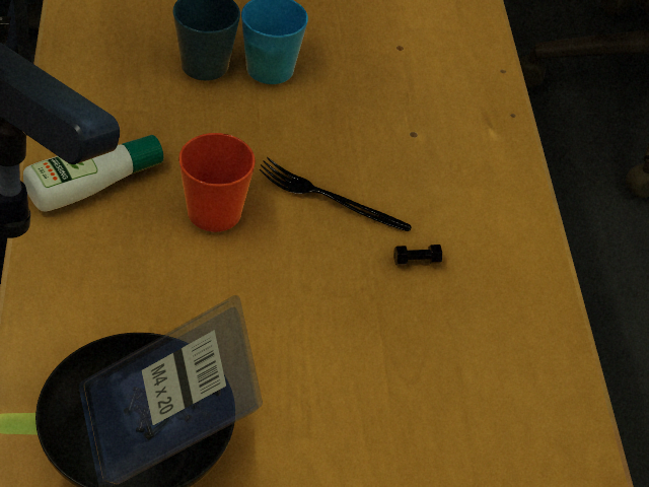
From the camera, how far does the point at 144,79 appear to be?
1.436 meters

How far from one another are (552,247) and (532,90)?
1402mm

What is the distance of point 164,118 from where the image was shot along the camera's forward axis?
139.5 centimetres

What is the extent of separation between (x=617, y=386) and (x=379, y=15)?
90.8 cm

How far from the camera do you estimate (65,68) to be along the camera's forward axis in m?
1.435

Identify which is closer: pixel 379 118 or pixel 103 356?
pixel 103 356

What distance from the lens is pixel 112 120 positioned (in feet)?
2.565

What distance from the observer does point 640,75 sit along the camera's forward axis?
2739 millimetres

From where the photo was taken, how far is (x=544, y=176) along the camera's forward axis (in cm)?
139.5

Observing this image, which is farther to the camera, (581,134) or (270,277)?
(581,134)

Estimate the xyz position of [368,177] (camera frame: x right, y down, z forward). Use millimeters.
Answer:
(50, -75, 1364)

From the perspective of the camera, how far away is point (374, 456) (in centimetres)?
111.6

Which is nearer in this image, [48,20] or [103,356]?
[103,356]

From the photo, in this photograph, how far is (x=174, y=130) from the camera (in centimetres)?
138.3

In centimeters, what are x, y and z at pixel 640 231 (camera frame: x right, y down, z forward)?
(63.0, -2.3, 240.2)

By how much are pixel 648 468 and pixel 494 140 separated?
0.853 meters

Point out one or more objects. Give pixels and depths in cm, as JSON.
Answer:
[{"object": "light blue cup", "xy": [267, 30], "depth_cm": 146.1}, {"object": "orange cup", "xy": [203, 168], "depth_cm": 128.7}, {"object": "clear plastic box", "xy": [162, 398], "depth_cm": 105.1}, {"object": "black fork", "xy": [299, 183], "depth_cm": 133.9}, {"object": "dark teal cup", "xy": [204, 42], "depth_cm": 138.6}]

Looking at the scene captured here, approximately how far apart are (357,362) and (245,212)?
22.6 cm
